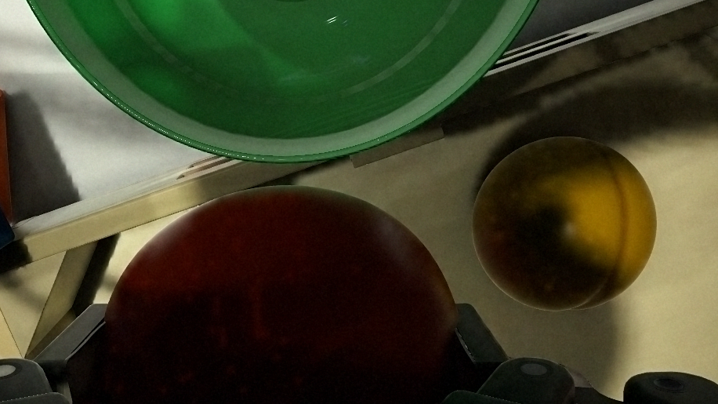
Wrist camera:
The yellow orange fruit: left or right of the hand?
right
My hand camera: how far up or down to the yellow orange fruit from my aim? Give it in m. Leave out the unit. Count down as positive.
-0.008
